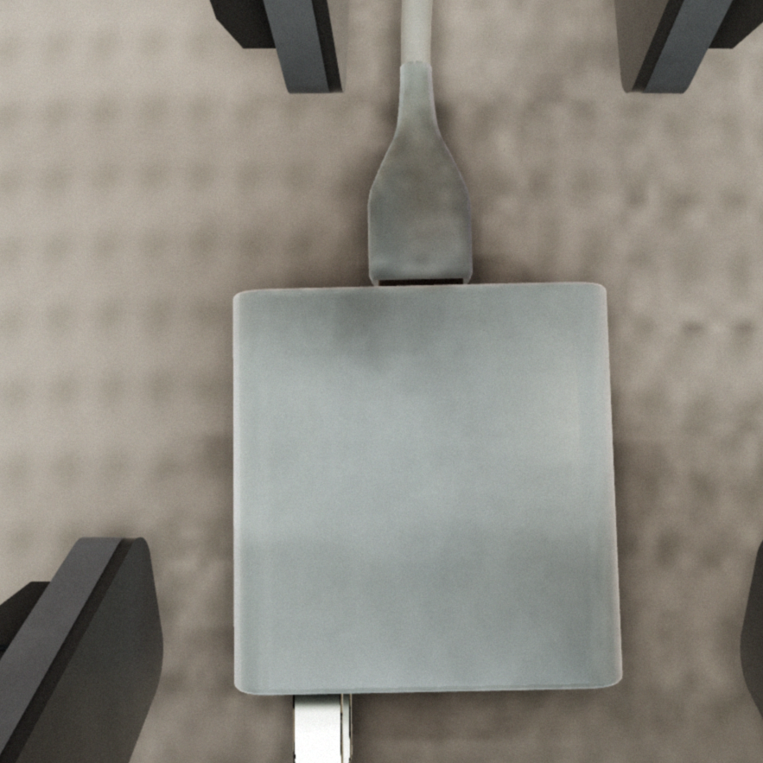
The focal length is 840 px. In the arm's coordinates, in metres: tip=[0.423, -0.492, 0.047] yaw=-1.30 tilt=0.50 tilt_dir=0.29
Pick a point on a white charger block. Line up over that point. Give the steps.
White charger block: at (413, 442)
Spot straight below the gripper: (450, 579)
Offset right in the image: about -0.005 m
Offset up in the image: about 0.019 m
Image right, in the arm's axes = (cos(yaw), sin(yaw)) = (cos(-1.30), sin(-1.30)) = (0.267, -0.964)
Image up, in the arm's axes = (-sin(yaw), cos(yaw)) = (0.964, 0.267)
Move = offset right * image right + offset up * image up = -0.005 * (0.267, -0.964) + 0.019 * (0.964, 0.267) = (0.017, 0.010) m
Target = tip + move = (0.423, -0.492) + (0.017, 0.010) = (0.440, -0.482) m
Length of the move = sqrt(0.017^2 + 0.010^2) = 0.01972 m
Already lined up (within 0.02 m)? 0.01972 < 0.02, so yes
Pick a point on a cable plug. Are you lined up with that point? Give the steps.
Cable plug: at (422, 211)
Spot straight below the gripper: (450, 579)
Offset right in the image: about -0.005 m
Offset up in the image: about 0.051 m
Image right, in the arm's axes = (cos(yaw), sin(yaw)) = (cos(-1.30), sin(-1.30)) = (0.267, -0.964)
Image up, in the arm's axes = (-sin(yaw), cos(yaw)) = (0.964, 0.267)
Move = offset right * image right + offset up * image up = -0.005 * (0.267, -0.964) + 0.051 * (0.964, 0.267) = (0.048, 0.018) m
Target = tip + move = (0.423, -0.492) + (0.048, 0.018) = (0.471, -0.474) m
Length of the move = sqrt(0.048^2 + 0.018^2) = 0.051 m
Lined up (within 0.02 m)? 0.051 >= 0.02, so no
